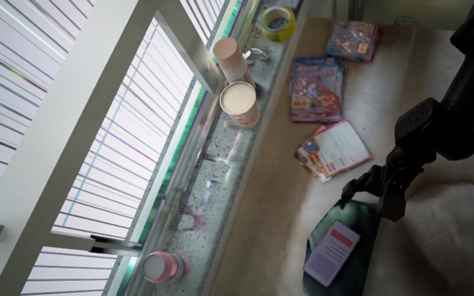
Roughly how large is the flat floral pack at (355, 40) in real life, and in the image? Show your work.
Actual size ≈ 14.9 cm
Endpoints: (328, 36), (373, 43)
Size in the image = sqrt((373 - 328)^2 + (43 - 36)^2) = 46 px
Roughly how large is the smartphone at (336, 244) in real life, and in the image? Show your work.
Actual size ≈ 15.9 cm
Endpoints: (314, 278), (348, 227)
Size in the image = sqrt((348 - 314)^2 + (278 - 227)^2) = 61 px
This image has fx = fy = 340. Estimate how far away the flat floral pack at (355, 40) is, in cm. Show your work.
Depth = focal length * actual size / size in the image = 340 * 14.9 / 46 = 110.1 cm
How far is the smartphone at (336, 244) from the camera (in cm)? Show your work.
Depth = focal length * actual size / size in the image = 340 * 15.9 / 61 = 88.6 cm
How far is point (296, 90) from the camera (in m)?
1.129
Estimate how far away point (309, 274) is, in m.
0.870
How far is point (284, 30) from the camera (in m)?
0.973
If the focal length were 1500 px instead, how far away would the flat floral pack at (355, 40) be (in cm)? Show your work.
Depth = focal length * actual size / size in the image = 1500 * 14.9 / 46 = 485.9 cm
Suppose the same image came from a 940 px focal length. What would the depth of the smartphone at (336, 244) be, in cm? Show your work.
Depth = focal length * actual size / size in the image = 940 * 15.9 / 61 = 245.0 cm
